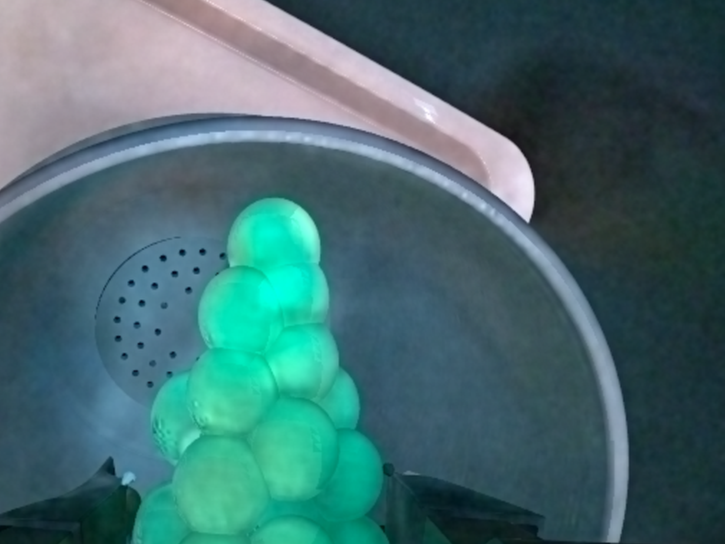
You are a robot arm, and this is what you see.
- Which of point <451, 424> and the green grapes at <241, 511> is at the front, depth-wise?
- the green grapes at <241, 511>
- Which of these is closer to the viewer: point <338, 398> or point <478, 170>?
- point <338, 398>
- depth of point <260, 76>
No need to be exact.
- 24 centimetres
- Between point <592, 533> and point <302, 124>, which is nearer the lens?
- point <302, 124>
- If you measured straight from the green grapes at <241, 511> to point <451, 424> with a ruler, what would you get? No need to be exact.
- 9 centimetres
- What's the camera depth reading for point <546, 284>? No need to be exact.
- 15 centimetres
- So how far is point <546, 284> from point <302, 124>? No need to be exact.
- 5 centimetres
